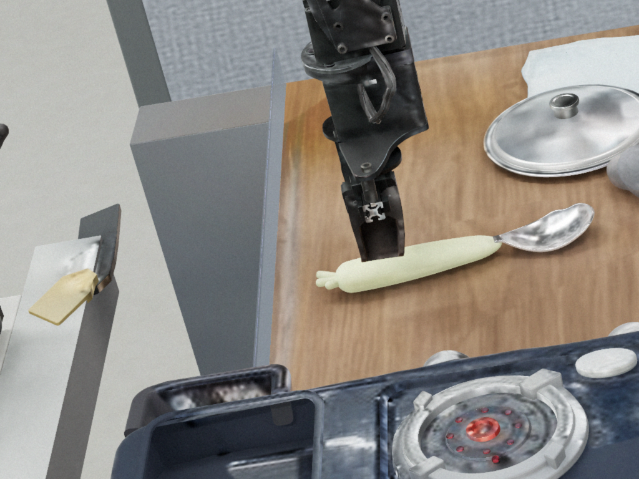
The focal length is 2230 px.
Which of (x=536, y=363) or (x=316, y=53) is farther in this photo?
(x=316, y=53)

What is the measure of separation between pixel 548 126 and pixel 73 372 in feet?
0.988

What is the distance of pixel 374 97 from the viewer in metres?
1.109

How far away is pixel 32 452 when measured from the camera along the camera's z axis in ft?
3.666

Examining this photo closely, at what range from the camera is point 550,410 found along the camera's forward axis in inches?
38.53

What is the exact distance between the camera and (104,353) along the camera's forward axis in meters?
1.249

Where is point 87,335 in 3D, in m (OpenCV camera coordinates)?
(-0.127, 0.052, 1.218)

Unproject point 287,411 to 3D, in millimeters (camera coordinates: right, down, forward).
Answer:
(-15, 80, 1037)

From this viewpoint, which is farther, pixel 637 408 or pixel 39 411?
pixel 39 411

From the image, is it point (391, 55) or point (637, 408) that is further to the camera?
point (391, 55)

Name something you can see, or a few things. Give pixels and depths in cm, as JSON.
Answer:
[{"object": "spoon", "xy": [370, 277], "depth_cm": 116.8}, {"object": "silver pot lid", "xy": [570, 138], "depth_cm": 124.1}]

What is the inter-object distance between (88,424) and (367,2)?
11.22 inches

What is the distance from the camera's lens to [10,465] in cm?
111.2

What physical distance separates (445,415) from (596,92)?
346 millimetres

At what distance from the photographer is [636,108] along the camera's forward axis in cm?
125.8

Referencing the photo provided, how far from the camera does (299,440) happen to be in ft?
3.447

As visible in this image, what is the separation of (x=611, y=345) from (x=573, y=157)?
239 mm

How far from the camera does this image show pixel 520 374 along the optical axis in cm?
101.3
